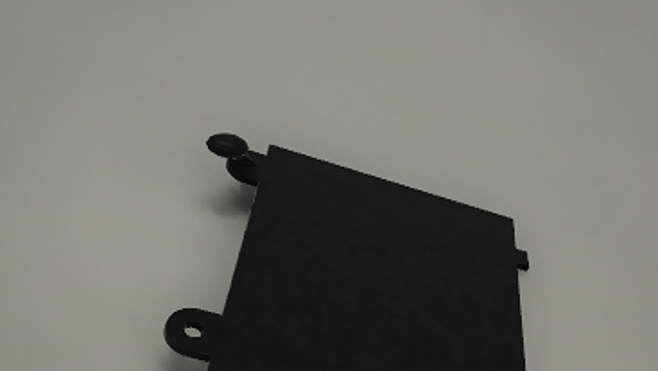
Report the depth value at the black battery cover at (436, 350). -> Roughly 4.8 inches
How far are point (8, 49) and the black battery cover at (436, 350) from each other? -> Roughly 3.8 inches
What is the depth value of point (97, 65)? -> Roughly 6.3 inches
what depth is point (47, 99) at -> Roughly 5.9 inches
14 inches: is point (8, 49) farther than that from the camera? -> Nope
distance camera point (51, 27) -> Roughly 6.5 inches
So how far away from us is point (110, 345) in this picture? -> Roughly 4.5 inches
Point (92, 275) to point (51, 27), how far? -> Roughly 2.5 inches
